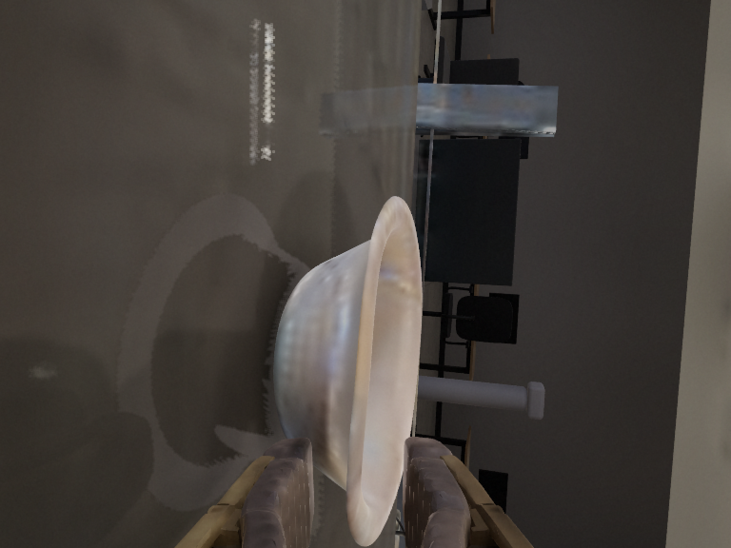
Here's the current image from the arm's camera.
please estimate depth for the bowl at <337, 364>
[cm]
18.8
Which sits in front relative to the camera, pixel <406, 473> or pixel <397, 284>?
pixel <406, 473>
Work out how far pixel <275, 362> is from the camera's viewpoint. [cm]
20.9
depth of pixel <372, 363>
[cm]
29.5
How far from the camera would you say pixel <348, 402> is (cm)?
18.4
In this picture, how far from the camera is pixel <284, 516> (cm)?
12.6
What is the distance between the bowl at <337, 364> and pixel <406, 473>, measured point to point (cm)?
5.1
